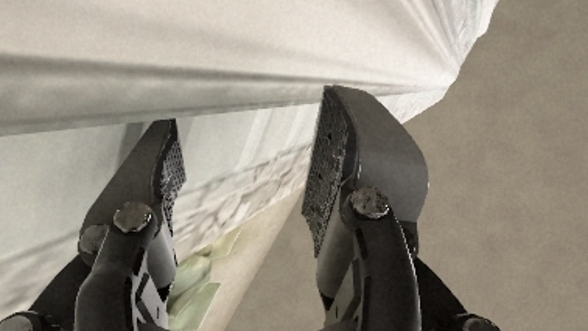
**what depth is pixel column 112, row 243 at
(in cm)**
In camera coordinates, pixel column 112, row 243 has a depth of 7 cm.

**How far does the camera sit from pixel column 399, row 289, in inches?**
Pixel column 399, row 289 lies at roughly 3 in from the camera.

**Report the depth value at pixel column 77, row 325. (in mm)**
From where the picture was taken, pixel column 77, row 325 is about 59 mm away.

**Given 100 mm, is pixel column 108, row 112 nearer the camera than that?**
Yes.

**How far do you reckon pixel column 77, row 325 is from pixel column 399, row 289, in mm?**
The direct distance between pixel column 77, row 325 and pixel column 399, row 289 works out to 56 mm.

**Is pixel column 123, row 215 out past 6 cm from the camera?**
Yes.

